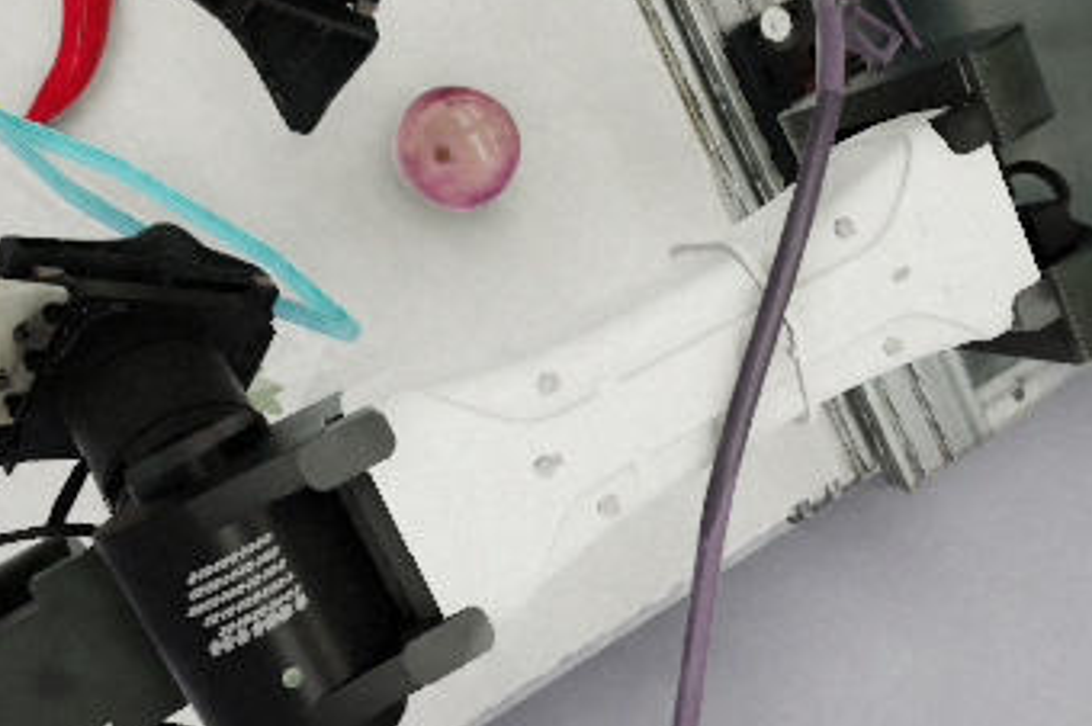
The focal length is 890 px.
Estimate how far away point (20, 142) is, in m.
0.418
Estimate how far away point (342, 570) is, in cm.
20.6
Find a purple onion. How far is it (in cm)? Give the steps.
Location: (444, 123)
Endpoints: (411, 101), (502, 192)
Size in the image = sqrt((502 - 411)^2 + (192 - 101)^2) = 129 px
Actual size ≈ 8.2 cm
Depth = focal length * actual size / size in the image = 890 * 8.2 / 129 = 56.6 cm
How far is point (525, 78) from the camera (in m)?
0.632
